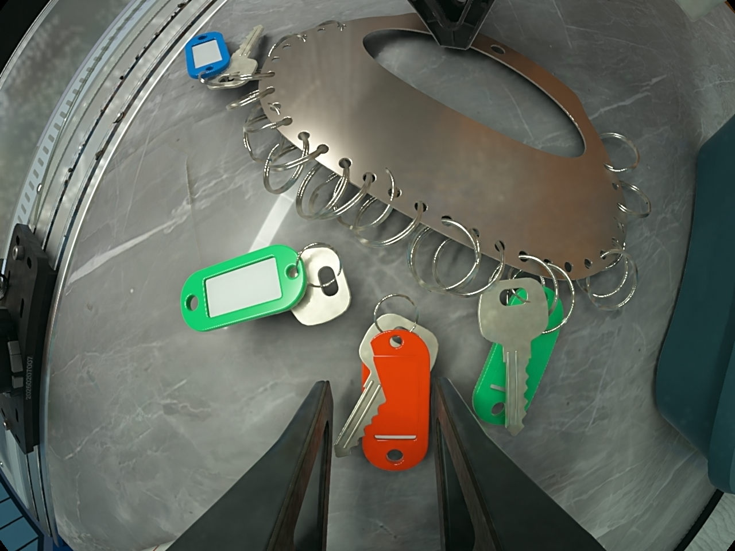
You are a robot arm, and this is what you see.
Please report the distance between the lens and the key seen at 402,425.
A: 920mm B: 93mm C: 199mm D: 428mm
B

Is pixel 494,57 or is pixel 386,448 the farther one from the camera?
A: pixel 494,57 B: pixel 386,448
A

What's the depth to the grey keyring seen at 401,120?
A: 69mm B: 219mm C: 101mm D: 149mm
C

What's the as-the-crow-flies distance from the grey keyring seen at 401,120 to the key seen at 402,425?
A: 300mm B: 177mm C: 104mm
C

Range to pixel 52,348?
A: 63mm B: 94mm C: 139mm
C

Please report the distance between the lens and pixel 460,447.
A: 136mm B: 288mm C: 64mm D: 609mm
C

